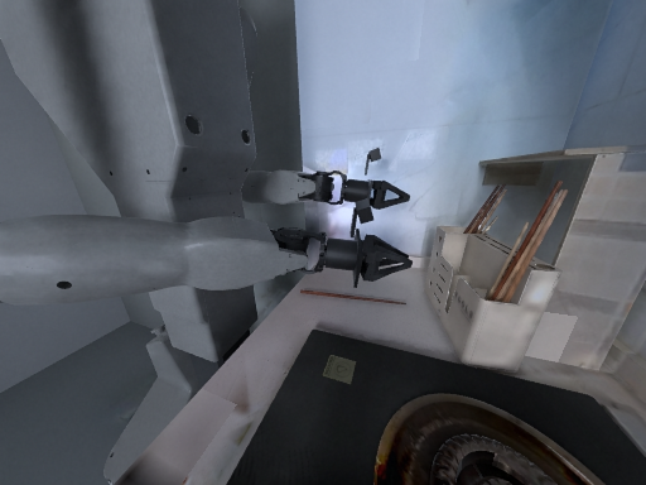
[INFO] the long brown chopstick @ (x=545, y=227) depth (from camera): 0.241 m.
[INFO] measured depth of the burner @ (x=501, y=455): 0.192 m.
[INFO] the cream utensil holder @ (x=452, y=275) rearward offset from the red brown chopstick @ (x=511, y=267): 0.095 m.
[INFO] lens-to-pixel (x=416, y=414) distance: 0.243 m.
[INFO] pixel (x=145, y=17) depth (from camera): 0.247 m.
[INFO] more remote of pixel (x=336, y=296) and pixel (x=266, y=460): Pixel (x=336, y=296).
